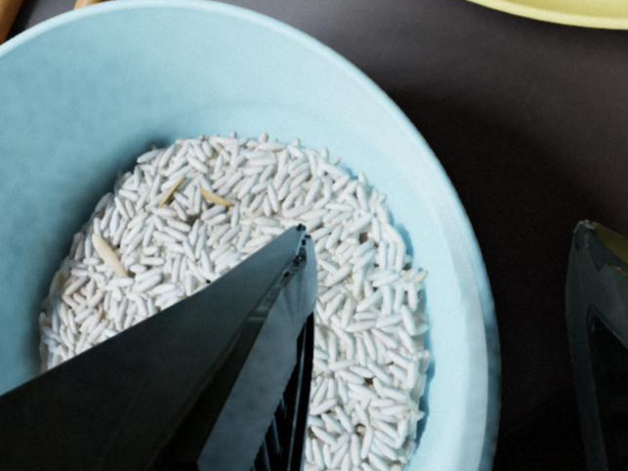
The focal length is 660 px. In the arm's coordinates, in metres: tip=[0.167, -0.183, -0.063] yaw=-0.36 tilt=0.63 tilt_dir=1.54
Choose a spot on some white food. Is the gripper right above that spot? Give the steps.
White food: at (375, 273)
Going straight down, the gripper lands at: (454, 262)
Error right in the picture ≈ -0.018 m
Error up in the picture ≈ -0.003 m
Picture right, in the arm's axes = (cos(yaw), sin(yaw)) = (cos(-0.36), sin(-0.36)) = (0.936, -0.352)
Picture up, in the arm's axes = (-sin(yaw), cos(yaw)) = (0.352, 0.936)
Move = error right * picture right + error up * picture up = -0.018 * (0.936, -0.352) + (-0.003) * (0.352, 0.936) = (-0.018, 0.004) m
Target = tip + move = (0.167, -0.183) + (-0.018, 0.004) = (0.149, -0.179) m
Length of the move = sqrt((-0.018)^2 + 0.004^2) = 0.018 m
Lined up (within 0.02 m)? 0.018 < 0.02, so yes
